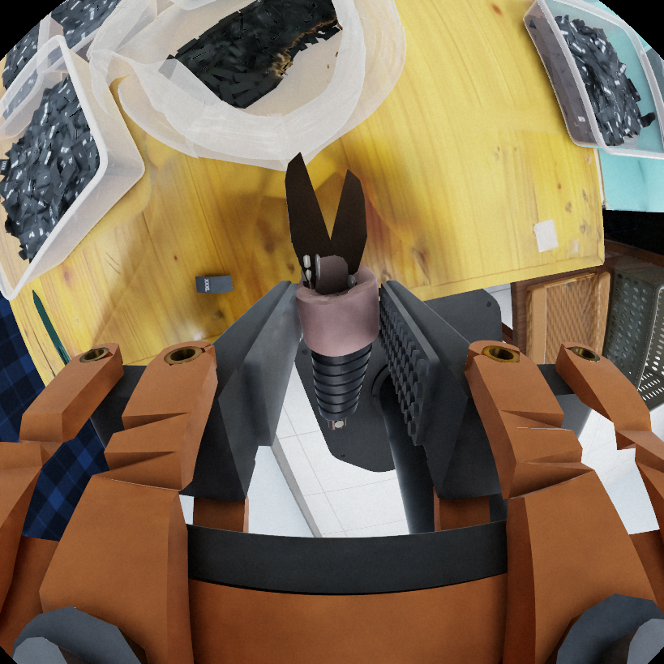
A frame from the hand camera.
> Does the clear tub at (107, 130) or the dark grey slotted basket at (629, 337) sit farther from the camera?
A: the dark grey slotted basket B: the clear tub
A
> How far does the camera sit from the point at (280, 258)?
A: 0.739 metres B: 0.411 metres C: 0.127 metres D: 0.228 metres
D
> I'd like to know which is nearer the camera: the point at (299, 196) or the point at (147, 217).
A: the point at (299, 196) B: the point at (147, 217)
A
